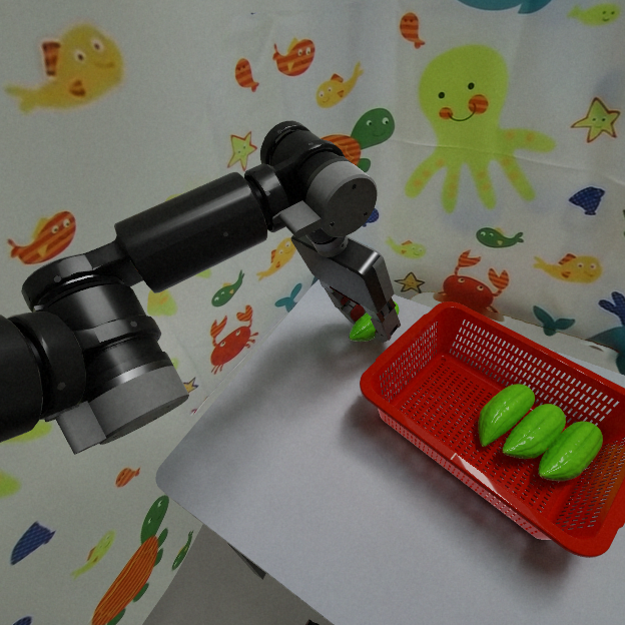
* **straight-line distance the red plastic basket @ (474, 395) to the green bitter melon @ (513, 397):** 7.2 cm.
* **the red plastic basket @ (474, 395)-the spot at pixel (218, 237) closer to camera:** The spot at pixel (218, 237).
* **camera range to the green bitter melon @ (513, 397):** 60.0 cm.
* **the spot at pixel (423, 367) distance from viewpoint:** 69.6 cm.
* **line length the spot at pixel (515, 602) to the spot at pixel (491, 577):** 3.4 cm.
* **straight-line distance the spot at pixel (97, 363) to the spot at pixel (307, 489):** 40.8 cm.
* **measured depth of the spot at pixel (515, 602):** 45.9 cm.
